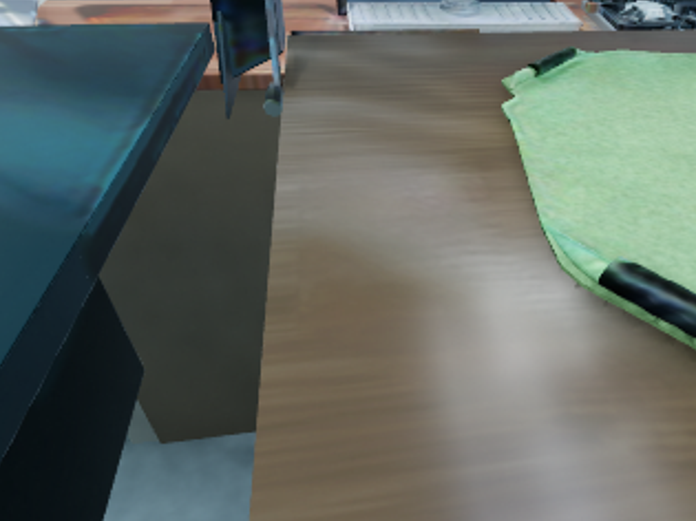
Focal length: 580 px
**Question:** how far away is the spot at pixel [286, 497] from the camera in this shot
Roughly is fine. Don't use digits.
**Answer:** Six inches

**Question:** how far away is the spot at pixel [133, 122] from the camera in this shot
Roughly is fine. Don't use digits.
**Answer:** Twelve inches

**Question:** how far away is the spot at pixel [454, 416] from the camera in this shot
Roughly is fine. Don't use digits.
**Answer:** Seven inches

